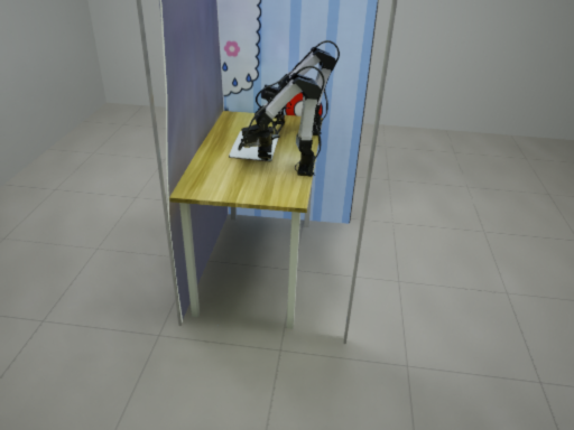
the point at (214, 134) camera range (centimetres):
256
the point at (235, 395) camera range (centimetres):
208
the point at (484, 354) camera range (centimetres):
232
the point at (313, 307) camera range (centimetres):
255
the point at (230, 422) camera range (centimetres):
197
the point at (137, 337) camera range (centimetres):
233
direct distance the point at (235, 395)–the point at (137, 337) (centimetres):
60
